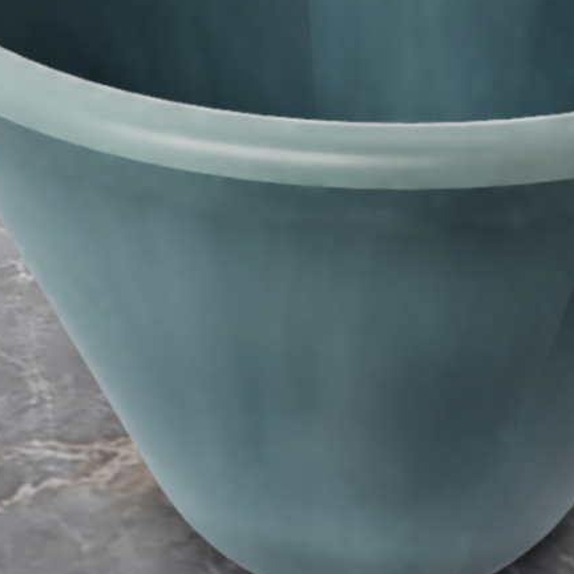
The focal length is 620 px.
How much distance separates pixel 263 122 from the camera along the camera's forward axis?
0.028 metres

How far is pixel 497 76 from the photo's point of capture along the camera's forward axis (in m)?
0.092

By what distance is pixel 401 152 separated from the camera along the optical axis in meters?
0.026

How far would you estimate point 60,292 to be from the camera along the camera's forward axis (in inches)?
1.87

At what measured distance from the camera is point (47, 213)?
38 millimetres

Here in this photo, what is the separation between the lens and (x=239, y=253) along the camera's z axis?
0.032m

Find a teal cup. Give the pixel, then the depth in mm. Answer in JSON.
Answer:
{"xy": [405, 320], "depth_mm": 33}
